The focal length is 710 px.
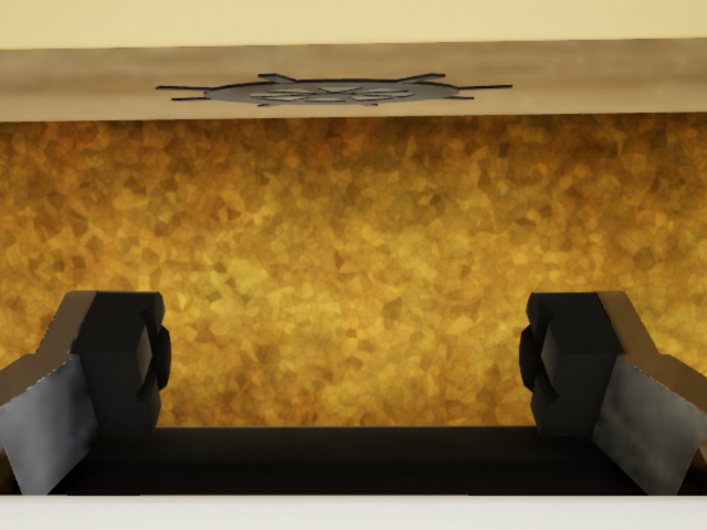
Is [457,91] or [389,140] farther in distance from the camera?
[389,140]

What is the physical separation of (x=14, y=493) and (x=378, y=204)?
0.171 meters

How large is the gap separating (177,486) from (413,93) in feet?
0.290

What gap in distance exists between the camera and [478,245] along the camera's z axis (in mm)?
246

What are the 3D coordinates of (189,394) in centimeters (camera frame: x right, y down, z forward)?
(-5.9, 4.7, 25.4)

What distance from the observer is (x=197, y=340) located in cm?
25.1

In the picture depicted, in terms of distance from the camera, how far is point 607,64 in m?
0.107

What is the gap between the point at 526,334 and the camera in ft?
0.401

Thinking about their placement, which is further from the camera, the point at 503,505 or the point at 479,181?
the point at 479,181

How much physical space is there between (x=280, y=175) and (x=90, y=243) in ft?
0.233

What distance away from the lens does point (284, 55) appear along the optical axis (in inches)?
3.63

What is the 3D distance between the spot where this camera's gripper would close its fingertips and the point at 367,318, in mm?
129

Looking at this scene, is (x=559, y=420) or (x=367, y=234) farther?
(x=367, y=234)

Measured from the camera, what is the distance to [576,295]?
11.4 cm

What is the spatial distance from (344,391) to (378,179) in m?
0.076

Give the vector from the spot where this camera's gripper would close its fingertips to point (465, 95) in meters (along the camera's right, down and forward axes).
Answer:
(0.026, -0.047, 0.036)

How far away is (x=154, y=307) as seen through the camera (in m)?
0.112

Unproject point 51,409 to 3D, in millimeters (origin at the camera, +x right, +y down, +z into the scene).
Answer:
(-42, 20, 99)

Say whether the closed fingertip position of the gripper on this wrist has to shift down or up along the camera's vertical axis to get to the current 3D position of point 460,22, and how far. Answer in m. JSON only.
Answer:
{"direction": "up", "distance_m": 0.038}

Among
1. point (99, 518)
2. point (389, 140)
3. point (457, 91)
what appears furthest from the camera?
point (389, 140)

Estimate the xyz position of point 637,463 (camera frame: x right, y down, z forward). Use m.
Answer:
(0.042, 0.029, 0.105)

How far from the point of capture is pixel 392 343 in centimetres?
25.1

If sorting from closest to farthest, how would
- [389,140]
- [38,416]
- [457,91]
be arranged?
[38,416] < [457,91] < [389,140]

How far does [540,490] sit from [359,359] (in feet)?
0.480

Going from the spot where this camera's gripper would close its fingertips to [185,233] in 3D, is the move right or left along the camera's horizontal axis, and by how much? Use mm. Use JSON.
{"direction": "left", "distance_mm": 57}

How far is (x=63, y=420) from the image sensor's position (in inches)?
4.00

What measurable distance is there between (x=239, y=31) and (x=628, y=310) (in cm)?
7.1
